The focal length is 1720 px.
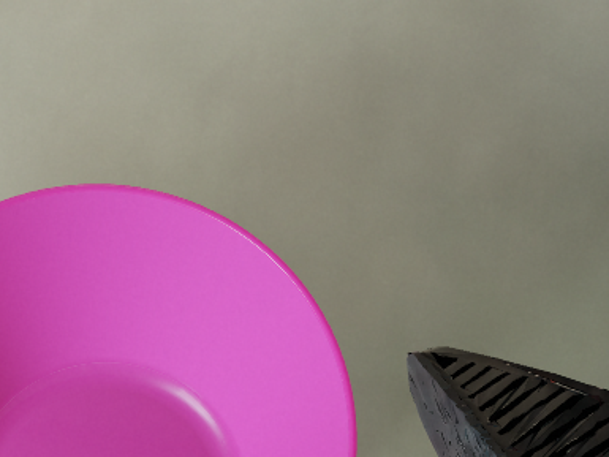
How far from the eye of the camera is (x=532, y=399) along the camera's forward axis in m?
0.23

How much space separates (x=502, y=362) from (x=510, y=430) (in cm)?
1.7

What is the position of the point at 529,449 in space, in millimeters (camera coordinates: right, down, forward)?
(29, 29, 221)

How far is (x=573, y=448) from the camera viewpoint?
0.722ft

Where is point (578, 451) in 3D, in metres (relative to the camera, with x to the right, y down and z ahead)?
(0.035, 0.029, 0.220)

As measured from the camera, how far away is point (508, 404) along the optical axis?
0.23 metres

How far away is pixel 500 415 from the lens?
231 millimetres

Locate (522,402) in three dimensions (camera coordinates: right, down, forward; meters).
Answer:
(0.029, 0.023, 0.231)

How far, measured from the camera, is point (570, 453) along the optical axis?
21.9cm

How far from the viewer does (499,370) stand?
23.9cm

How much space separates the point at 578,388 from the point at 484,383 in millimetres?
13

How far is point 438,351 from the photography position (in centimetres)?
24.7

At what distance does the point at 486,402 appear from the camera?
237 millimetres

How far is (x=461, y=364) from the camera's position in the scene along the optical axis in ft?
0.80
